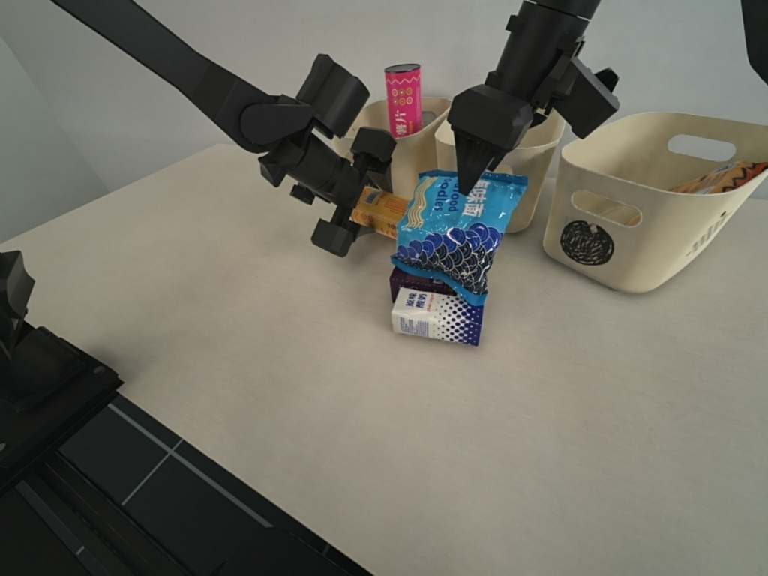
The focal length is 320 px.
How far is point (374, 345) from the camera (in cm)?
39.5
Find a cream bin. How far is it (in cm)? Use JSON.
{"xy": [616, 170], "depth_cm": 52.3}
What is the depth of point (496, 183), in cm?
37.9
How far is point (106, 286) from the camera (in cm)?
54.6
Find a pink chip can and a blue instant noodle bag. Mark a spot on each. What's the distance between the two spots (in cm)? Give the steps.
Pink chip can: at (410, 104), depth ≈ 59.8 cm
Blue instant noodle bag: at (467, 227), depth ≈ 37.5 cm
Difference across the image ≈ 27.8 cm
Depth difference = 59.8 - 37.5 = 22.3 cm
Total distance = √(difference across the image² + depth difference²) = √(27.8² + 22.3²) = 35.6 cm
